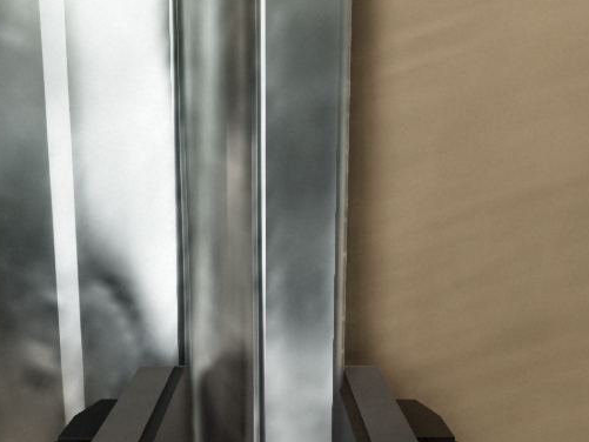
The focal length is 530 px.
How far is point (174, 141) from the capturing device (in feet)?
0.25

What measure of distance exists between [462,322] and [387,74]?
0.04m

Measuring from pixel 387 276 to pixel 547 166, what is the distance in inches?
1.23

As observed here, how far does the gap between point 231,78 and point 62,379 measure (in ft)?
0.17

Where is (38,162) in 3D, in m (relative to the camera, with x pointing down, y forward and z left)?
(-0.009, 0.077, 0.038)

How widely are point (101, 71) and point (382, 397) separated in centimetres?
5.9

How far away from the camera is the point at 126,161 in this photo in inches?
3.06

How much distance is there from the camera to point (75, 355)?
8.1 cm

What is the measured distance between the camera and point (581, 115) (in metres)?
0.09

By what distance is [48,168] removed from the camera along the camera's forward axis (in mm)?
77

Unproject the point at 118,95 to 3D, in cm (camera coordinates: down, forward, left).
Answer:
(-1.8, 7.7, 2.6)

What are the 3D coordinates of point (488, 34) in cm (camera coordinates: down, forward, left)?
(-2.9, 8.6, -3.0)

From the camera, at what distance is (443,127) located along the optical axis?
0.286 ft

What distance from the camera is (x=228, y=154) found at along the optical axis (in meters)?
0.07

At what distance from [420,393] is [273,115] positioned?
0.06m

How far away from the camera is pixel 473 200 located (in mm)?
89

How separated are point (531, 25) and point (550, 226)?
0.105 feet

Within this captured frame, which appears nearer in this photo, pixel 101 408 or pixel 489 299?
pixel 101 408

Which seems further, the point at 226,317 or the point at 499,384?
the point at 499,384

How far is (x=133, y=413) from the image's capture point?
0.06 m
